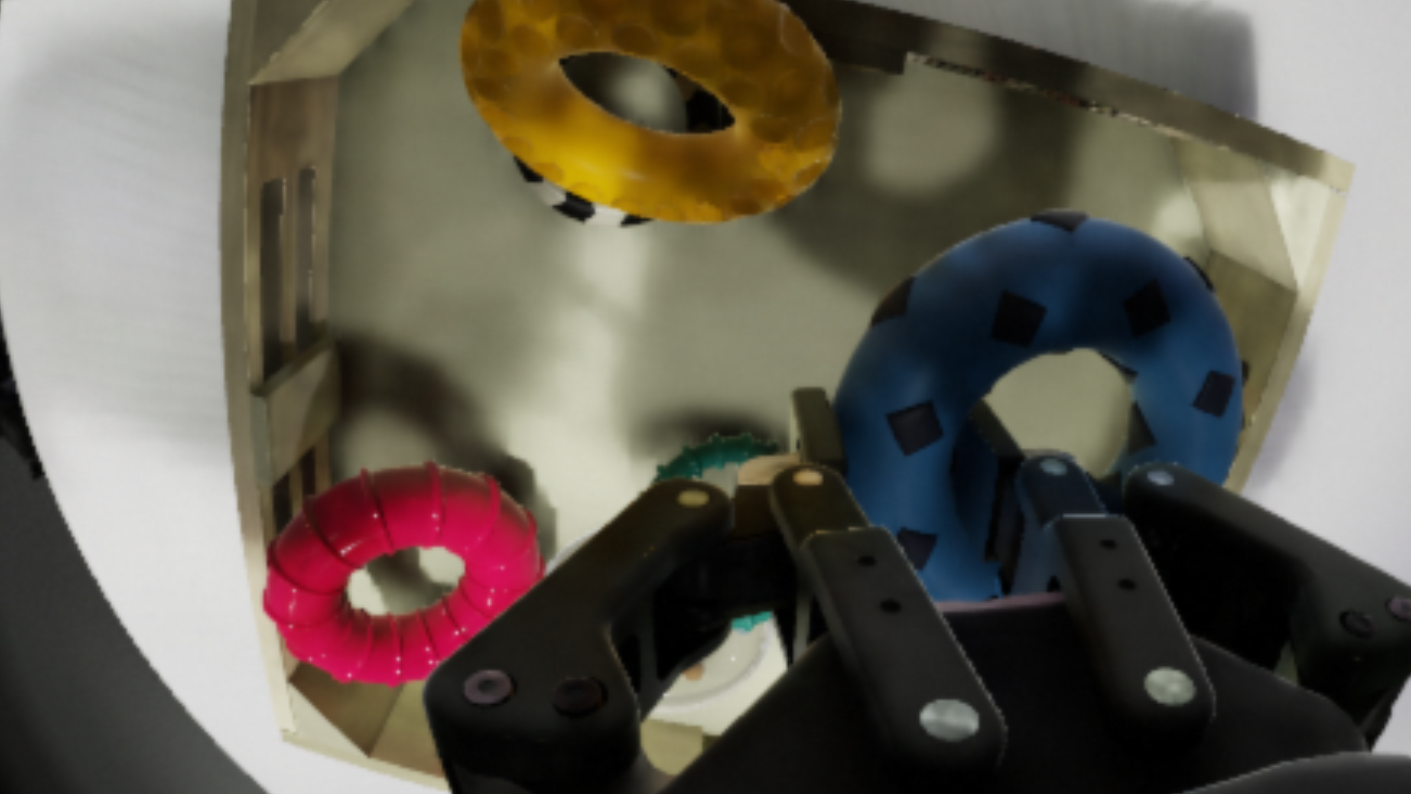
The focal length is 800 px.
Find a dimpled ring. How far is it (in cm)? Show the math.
Location: (531, 99)
Opposite edges: (465, 15), (836, 146)
Apparent size = sqrt((836 - 465)^2 + (146 - 15)^2) = 393 px
True size ≈ 8.3 cm
Distance = focal length * true size / apparent size = 800 * 8.3 / 393 = 16.9 cm
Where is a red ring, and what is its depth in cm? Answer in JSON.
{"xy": [320, 551], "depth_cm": 20.5}
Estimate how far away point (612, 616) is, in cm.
9.3
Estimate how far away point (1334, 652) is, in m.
0.070
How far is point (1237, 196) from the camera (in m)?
0.184
